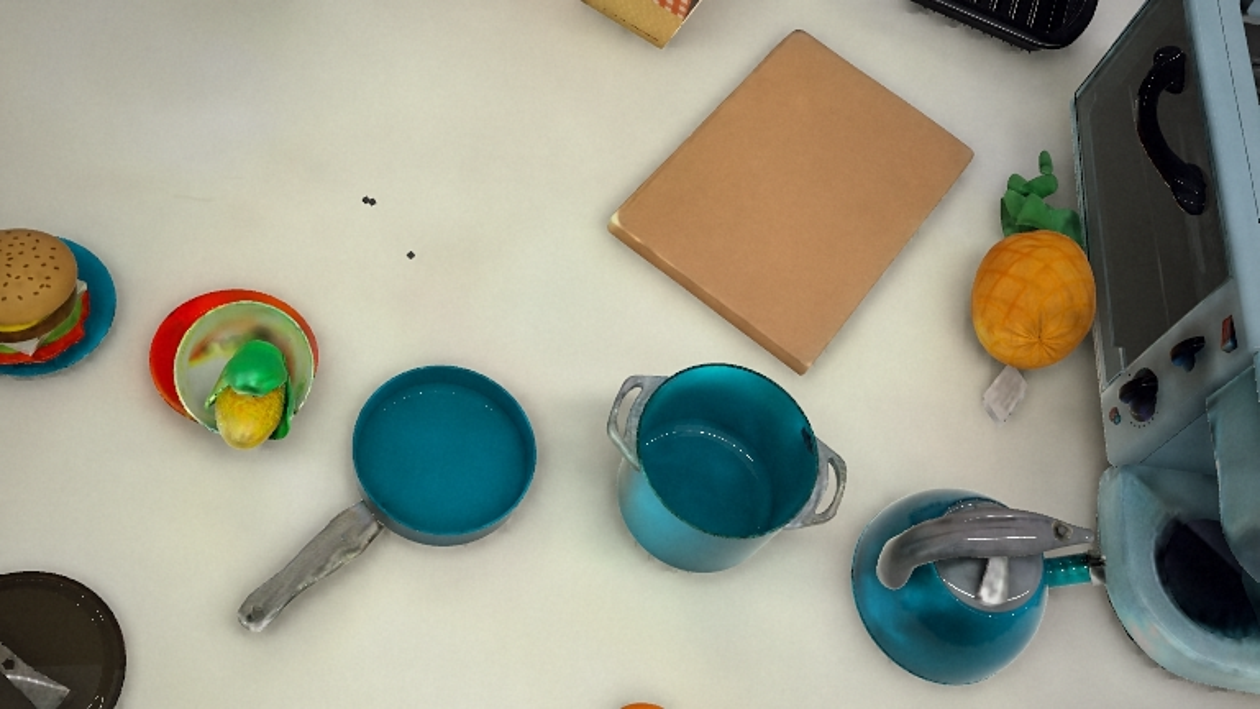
Please work out how wide the teal pot near (698, 471) is. Answer in inches. 5.2in
distance from camera to the teal frying pan near (476, 473) (inches)? 33.6in
Can I get the width of the brown cutting board (inches)? 6.9in
Could you estimate how far the teal kettle near (919, 608) is from the camera (inches)? 32.4in
